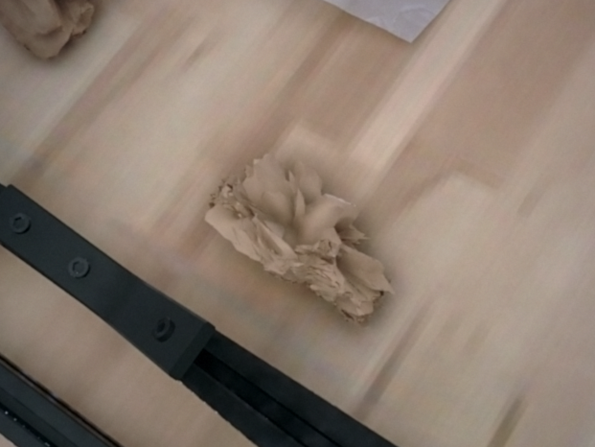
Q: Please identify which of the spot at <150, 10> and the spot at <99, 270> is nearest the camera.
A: the spot at <99, 270>
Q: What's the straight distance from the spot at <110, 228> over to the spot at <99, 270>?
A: 3.5 cm
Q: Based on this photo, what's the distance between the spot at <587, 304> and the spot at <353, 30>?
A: 15.6 cm
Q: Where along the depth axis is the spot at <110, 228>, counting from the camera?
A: 30.1 cm
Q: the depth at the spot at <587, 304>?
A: 29.0 cm
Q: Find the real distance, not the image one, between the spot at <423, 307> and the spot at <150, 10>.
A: 18.3 cm
